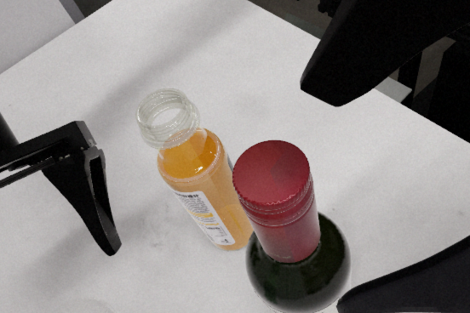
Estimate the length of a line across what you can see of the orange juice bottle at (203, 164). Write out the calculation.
Real span: about 5.1 cm
Edges: (169, 188), (226, 150)
Span in pixels = sqrt((226 - 169)^2 + (188 - 150)^2) = 69 px
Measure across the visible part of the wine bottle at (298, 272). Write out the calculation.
Real span: about 5.6 cm
Edges: (253, 288), (351, 255)
Span in pixels = sqrt((351 - 253)^2 + (288 - 255)^2) = 103 px
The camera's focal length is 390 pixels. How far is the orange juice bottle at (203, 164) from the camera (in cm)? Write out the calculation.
Depth = focal length * real span / span in pixels = 390 * 5.1 / 69 = 28.8 cm
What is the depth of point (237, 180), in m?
0.144
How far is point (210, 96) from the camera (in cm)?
50.5
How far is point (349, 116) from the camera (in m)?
0.446
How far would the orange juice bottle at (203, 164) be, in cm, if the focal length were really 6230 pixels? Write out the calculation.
Depth = focal length * real span / span in pixels = 6230 * 5.1 / 69 = 460.5 cm
